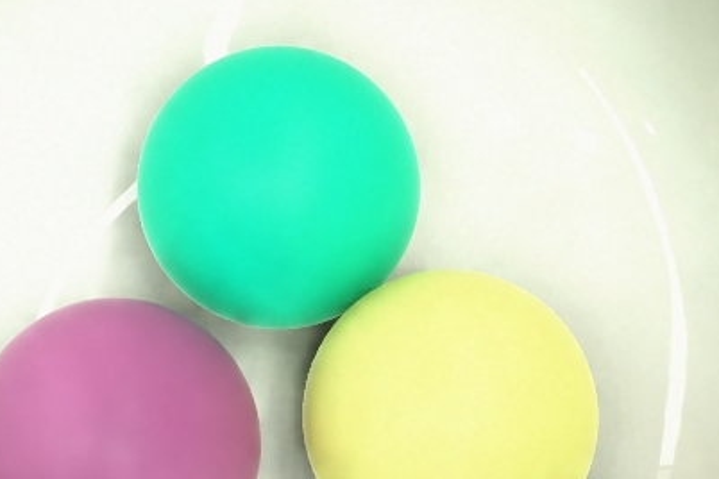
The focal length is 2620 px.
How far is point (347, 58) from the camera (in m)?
0.391
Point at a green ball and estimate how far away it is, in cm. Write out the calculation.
Position in the image: (315, 143)
Endpoints: (136, 186), (419, 186)
Span in pixels = 419 − 136 = 283 px
Real span ≈ 3.9 cm
Depth = focal length × real span / span in pixels = 2620 × 3.9 / 283 = 36.1 cm
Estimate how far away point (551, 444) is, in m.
0.340
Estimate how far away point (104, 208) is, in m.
0.387
